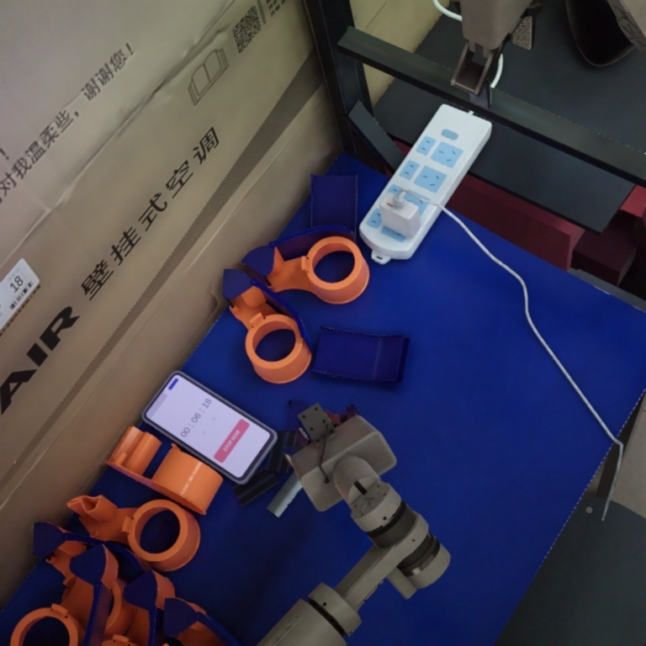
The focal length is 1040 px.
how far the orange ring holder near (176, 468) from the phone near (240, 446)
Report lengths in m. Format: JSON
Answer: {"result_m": 0.10}
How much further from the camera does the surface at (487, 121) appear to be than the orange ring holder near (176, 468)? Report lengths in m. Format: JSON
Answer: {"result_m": 0.19}
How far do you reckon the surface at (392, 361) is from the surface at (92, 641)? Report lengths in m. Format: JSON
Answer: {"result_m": 0.49}
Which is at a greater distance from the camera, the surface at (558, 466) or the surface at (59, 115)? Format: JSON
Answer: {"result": "surface at (558, 466)"}
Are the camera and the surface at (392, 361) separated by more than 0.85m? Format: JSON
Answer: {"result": true}
